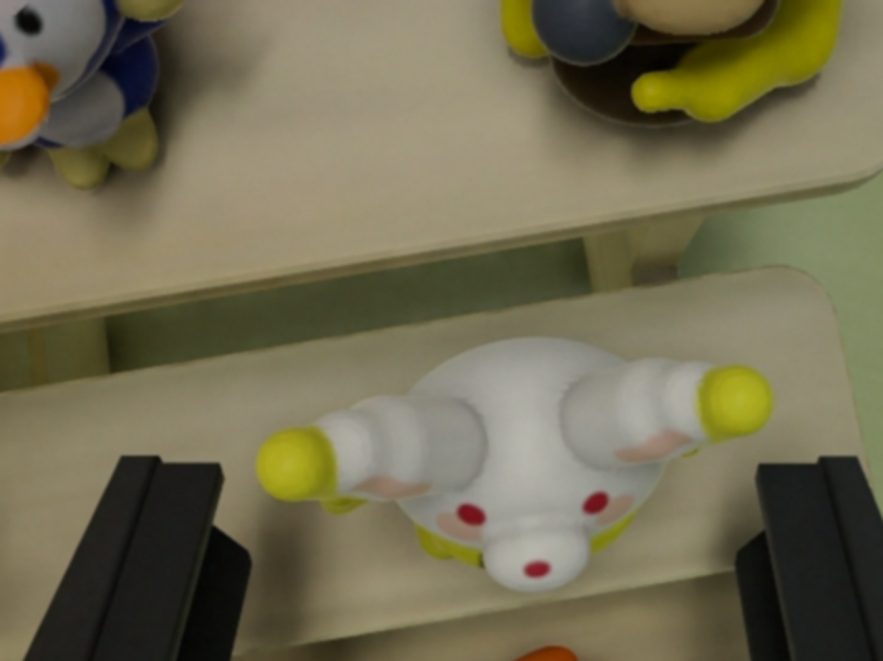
(1) How far forward must the end effector still travel before its fingertips draw even with pixel column 65, row 375? Round it.
Solution: 9 cm.
(2) what depth is pixel column 118, row 141 at
Round it.
Solution: 13 cm.
(3) Is pixel column 529, row 166 at a distance of less than 2 cm from the tips of the gripper fingers?
Solution: Nope.
(4) is pixel column 65, row 375 left of the jaws
Solution: Yep.
